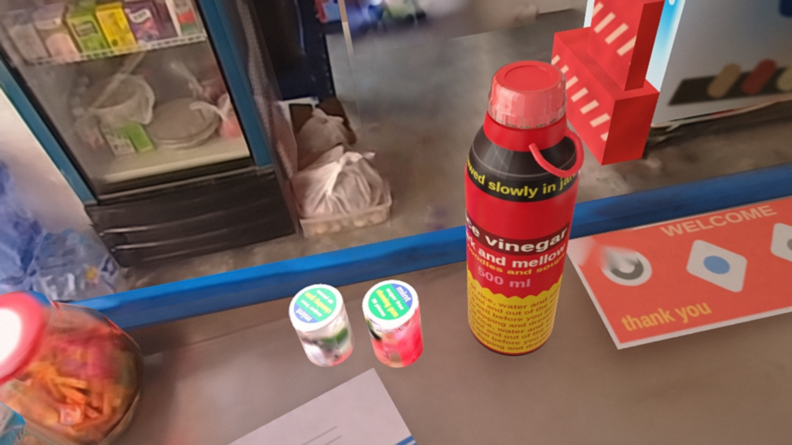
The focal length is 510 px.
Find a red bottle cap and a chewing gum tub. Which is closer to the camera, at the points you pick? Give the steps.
Red bottle cap: at (541, 76), depth ~ 32.9 cm
Chewing gum tub: at (324, 344), depth ~ 47.8 cm
Depths: 32.9 < 47.8
Closer to the camera: red bottle cap
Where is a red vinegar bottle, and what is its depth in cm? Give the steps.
Location: (511, 262)
Edges: (465, 220), (568, 239)
Apparent size = sqrt((568 - 465)**2 + (239 - 220)**2) = 105 px
Actual size ~ 8.0 cm
Distance = focal length * actual size / apparent size = 510 * 8.0 / 105 = 38.9 cm
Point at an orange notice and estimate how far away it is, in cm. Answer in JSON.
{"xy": [661, 276], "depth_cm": 54.1}
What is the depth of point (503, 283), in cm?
41.6
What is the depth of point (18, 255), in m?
1.463
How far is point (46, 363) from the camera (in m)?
0.421
